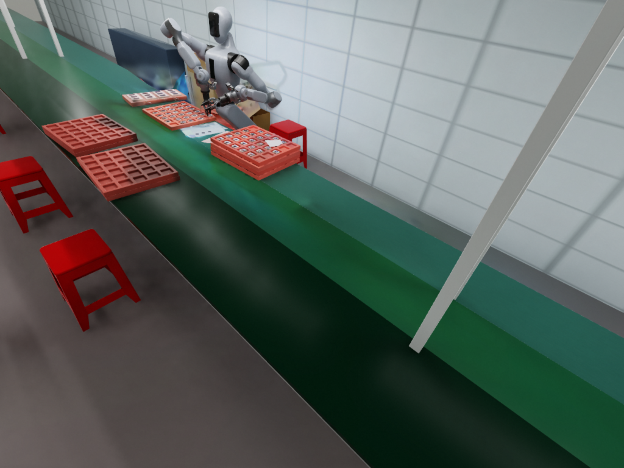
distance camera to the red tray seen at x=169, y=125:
2.32m
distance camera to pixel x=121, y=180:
1.66m
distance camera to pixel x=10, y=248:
2.26m
